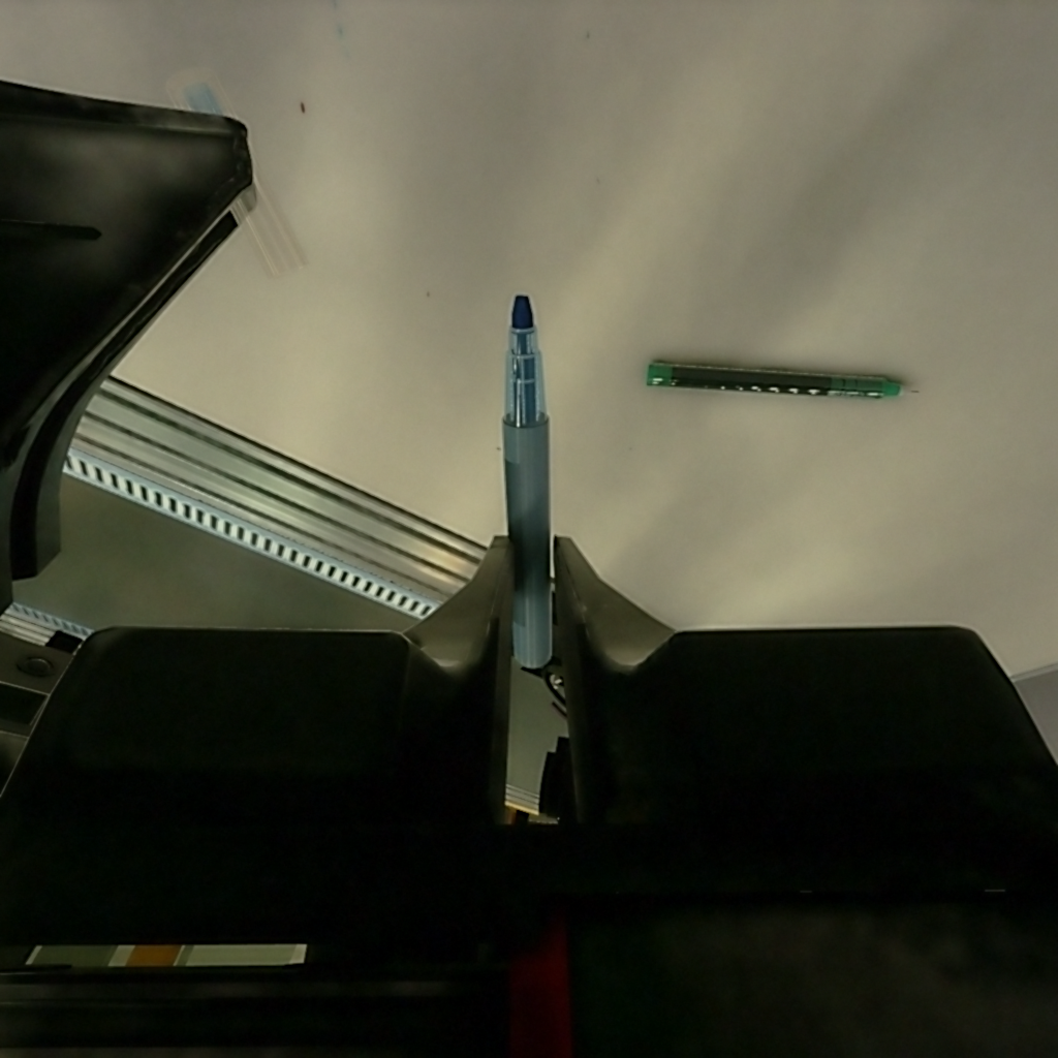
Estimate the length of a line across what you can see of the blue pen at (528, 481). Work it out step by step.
True size: about 1.1 cm
Edges: (504, 481), (549, 481)
Size in pixels = 549 - 504 = 45 px
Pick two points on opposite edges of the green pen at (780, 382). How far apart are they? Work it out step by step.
True size: about 12.4 cm
Edges: (646, 374), (918, 391)
Size in pixels = sqrt((918 - 646)^2 + (391 - 374)^2) = 273 px
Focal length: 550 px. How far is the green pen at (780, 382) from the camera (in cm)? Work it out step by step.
Distance from the camera = focal length * true size / size in pixels = 550 * 12.4 / 273 = 25.0 cm
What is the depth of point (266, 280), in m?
0.275
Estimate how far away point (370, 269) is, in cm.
26.0
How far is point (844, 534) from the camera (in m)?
0.333
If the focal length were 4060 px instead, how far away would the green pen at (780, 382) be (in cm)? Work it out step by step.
Distance from the camera = focal length * true size / size in pixels = 4060 * 12.4 / 273 = 184.4 cm
